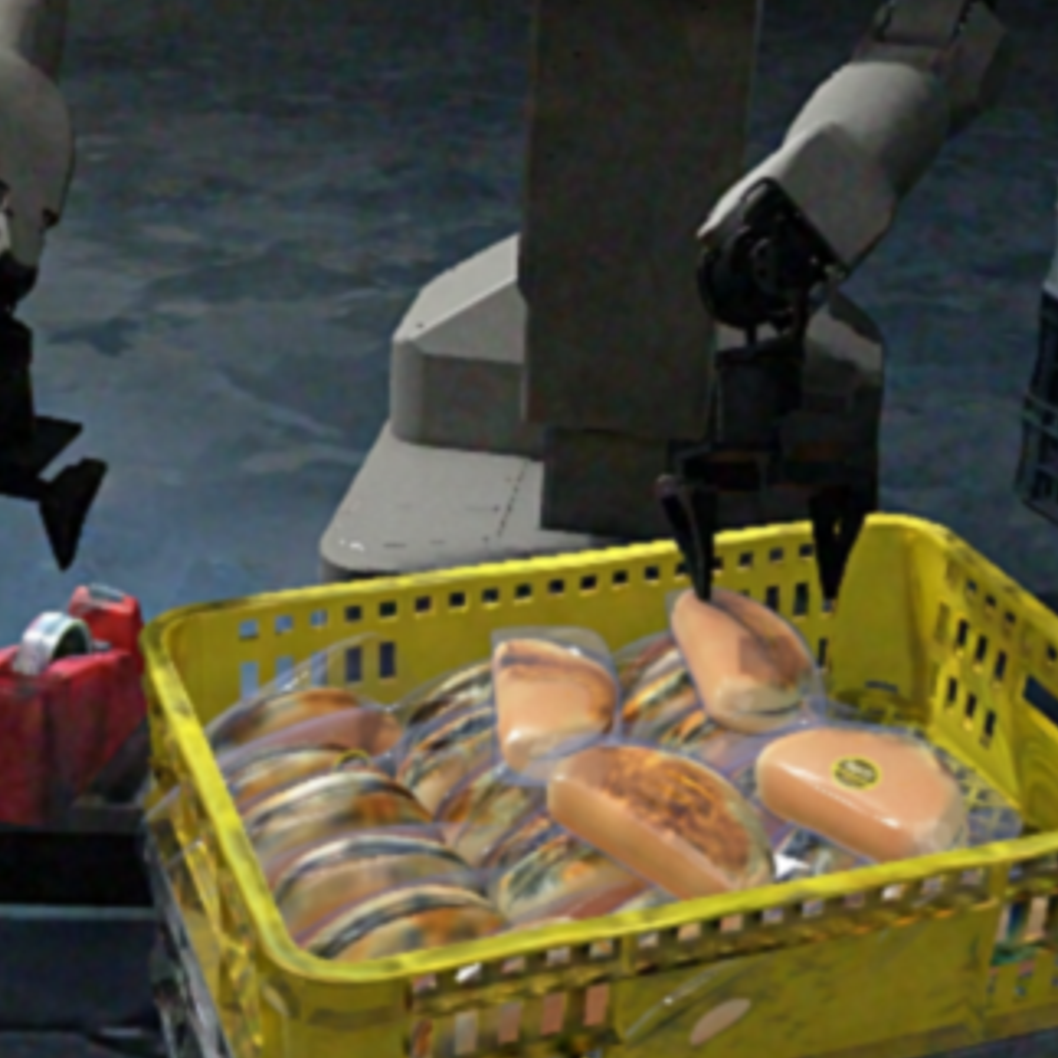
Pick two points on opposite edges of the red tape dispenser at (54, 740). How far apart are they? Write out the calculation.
True size ≈ 15.5 cm
Endpoints: (54, 610), (54, 818)
Size in the image = 818 - 610 = 208 px
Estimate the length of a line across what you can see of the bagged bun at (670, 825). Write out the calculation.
True size ≈ 8.4 cm
Endpoints: (638, 877), (710, 764)
Size in the image = √((710 - 638)² + (877 - 764)²) = 134 px
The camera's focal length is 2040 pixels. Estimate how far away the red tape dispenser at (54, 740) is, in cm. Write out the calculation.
Distance from the camera = focal length · true size / size in the image = 2040 · 15.5 / 208 = 152.0 cm
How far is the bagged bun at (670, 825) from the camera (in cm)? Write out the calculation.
Distance from the camera = focal length · true size / size in the image = 2040 · 8.4 / 134 = 127.9 cm
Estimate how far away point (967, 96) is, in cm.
161.1
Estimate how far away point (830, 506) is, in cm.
137.2
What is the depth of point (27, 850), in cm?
153.1
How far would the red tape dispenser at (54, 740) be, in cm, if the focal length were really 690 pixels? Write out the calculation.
Distance from the camera = focal length · true size / size in the image = 690 · 15.5 / 208 = 51.4 cm
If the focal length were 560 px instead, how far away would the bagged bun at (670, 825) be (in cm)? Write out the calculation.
Distance from the camera = focal length · true size / size in the image = 560 · 8.4 / 134 = 35.1 cm
